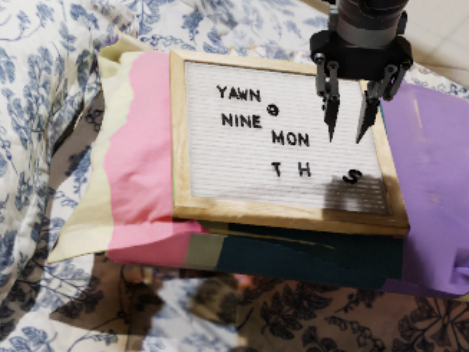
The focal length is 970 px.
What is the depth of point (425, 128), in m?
1.060
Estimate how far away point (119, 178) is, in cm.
94.2
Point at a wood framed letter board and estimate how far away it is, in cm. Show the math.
Location: (200, 144)
Opposite edges: (169, 132), (391, 153)
Span in the image = √((391 - 169)² + (153 - 132)²) = 223 px
Physical span ≈ 23.0 cm
Distance = focal length · physical span / span in the image = 970 · 23.0 / 223 = 100.0 cm
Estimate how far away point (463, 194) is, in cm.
99.0
